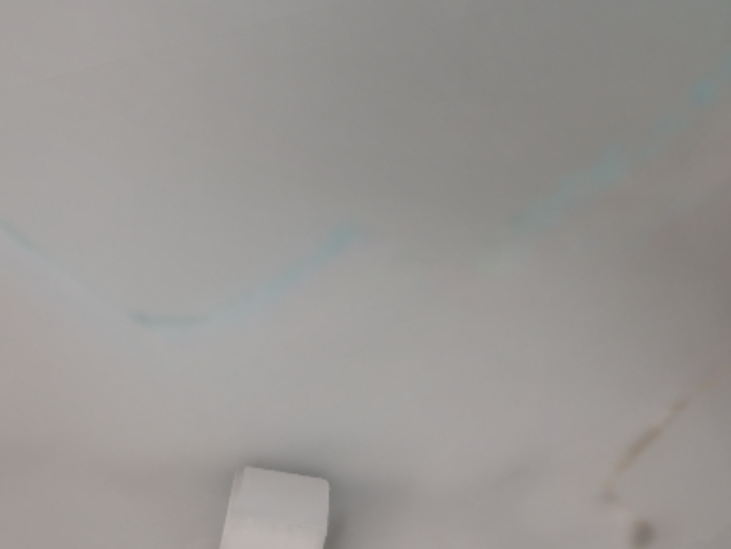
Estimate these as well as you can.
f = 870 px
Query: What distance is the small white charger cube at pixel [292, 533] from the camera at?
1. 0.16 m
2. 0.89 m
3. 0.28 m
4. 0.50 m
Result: 3.
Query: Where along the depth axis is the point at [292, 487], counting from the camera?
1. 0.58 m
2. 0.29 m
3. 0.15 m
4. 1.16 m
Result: 2.
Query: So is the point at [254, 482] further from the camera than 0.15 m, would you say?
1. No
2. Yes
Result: 2.
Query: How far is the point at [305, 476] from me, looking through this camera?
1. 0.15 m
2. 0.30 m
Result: 2.
